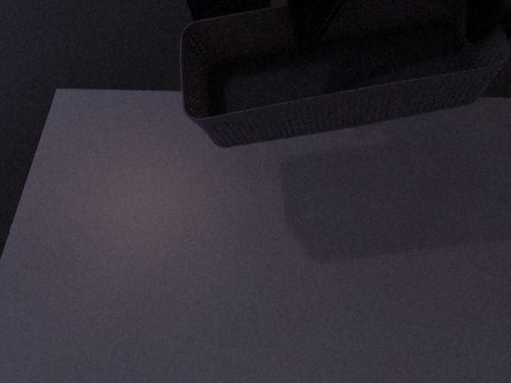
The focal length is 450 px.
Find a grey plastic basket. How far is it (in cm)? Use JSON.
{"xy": [277, 86], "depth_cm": 40.4}
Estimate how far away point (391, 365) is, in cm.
41.7
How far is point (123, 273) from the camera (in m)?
0.470
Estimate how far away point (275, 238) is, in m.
0.476
